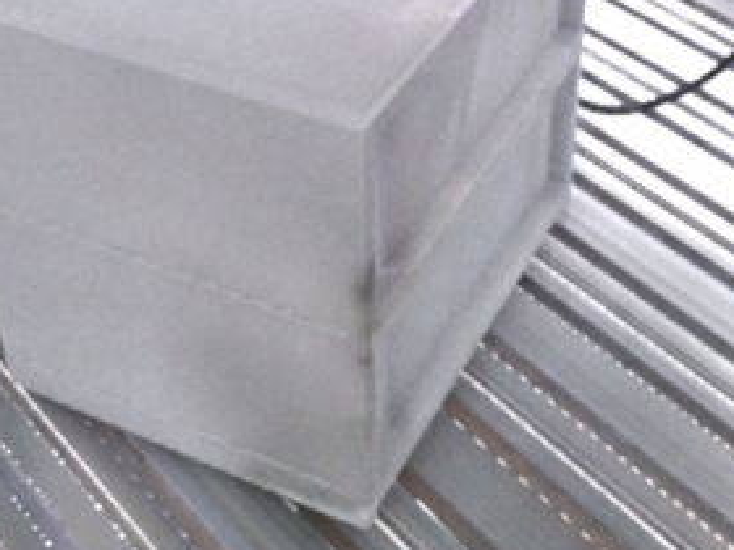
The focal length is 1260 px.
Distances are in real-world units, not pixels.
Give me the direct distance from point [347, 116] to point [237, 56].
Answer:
about 5.3 centimeters
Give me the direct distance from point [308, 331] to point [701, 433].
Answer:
about 19.8 centimeters
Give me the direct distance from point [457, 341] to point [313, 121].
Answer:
about 20.1 centimeters
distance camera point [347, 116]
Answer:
about 39.1 centimeters
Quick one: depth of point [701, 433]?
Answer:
about 55.3 centimeters
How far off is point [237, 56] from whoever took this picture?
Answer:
about 42.0 centimeters
